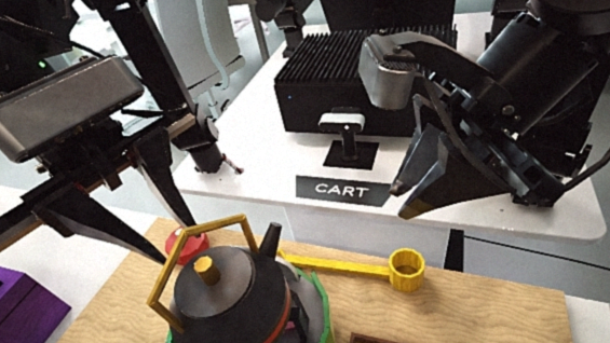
the ladle seen at (407, 264) vs the kettle lid seen at (218, 292) closest: kettle lid
depth at the point at (175, 250) (m): 0.218
more distant of the point at (227, 250) / the point at (458, 245): point at (458, 245)
depth excess of the point at (21, 341) over the point at (437, 184) (m): 0.160
nearest pick (the point at (36, 51), the point at (94, 282)): point at (36, 51)
